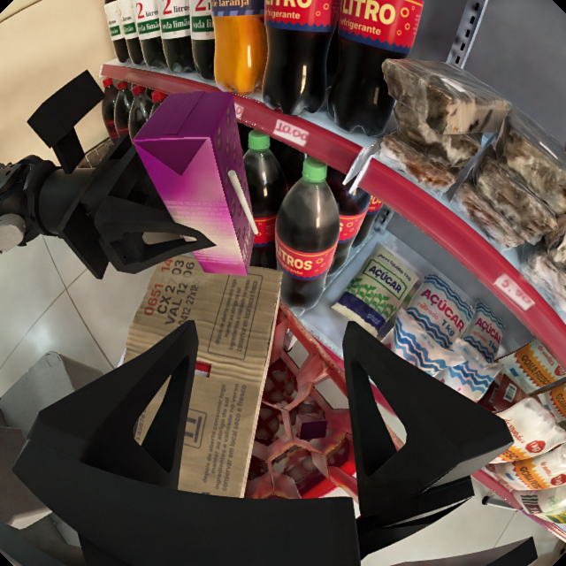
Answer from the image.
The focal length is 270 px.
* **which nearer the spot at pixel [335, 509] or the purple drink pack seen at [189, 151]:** spot at pixel [335, 509]
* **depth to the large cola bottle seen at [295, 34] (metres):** 0.191
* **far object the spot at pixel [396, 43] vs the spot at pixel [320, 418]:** spot at pixel [320, 418]
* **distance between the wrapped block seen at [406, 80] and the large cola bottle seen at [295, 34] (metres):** 0.134
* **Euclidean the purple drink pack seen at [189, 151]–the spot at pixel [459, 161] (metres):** 0.219
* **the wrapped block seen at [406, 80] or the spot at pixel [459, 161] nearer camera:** wrapped block seen at [406, 80]
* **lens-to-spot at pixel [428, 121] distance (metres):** 0.160
